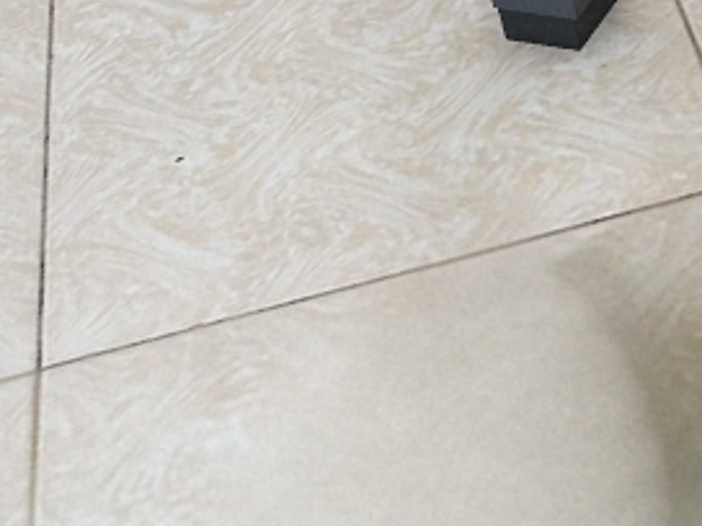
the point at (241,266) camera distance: 84 centimeters
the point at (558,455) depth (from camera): 72 centimeters
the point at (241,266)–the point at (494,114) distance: 13 centimeters
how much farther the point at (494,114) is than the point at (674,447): 16 centimeters
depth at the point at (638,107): 85 centimeters
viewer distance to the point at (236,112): 92 centimeters
